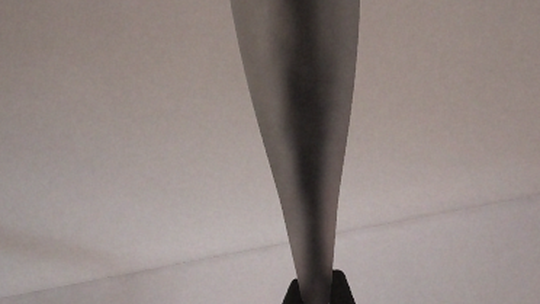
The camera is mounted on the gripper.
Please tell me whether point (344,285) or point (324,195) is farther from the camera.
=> Point (344,285)
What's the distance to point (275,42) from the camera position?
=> 68 mm
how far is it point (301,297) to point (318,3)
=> 68 mm
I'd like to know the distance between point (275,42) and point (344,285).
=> 61 mm
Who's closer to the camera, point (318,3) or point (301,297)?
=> Point (318,3)
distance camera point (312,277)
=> 99 mm
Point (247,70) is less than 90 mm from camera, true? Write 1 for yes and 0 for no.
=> 1
